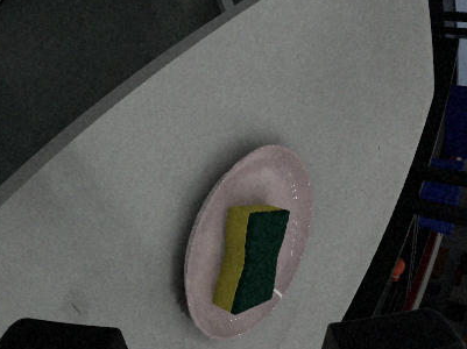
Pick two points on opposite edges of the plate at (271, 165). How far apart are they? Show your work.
Actual size ≈ 18.3 cm
Opposite edges: (209, 337), (286, 146)
Size in the image = √((286 − 209)² + (337 − 146)²) = 206 px
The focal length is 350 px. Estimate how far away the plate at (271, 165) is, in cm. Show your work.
Depth = focal length × actual size / size in the image = 350 × 18.3 / 206 = 31.1 cm
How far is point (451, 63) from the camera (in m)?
1.529
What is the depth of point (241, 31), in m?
0.266
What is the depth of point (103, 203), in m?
0.199
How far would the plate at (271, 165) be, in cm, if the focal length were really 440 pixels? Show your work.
Depth = focal length × actual size / size in the image = 440 × 18.3 / 206 = 39.1 cm
